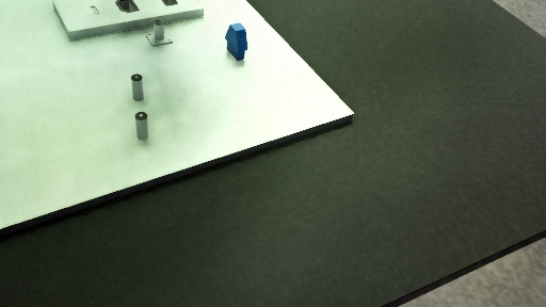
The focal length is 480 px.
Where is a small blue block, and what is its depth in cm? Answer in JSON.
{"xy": [236, 47], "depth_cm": 38.7}
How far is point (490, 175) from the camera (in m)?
0.35
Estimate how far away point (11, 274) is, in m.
0.25
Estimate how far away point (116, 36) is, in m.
0.40
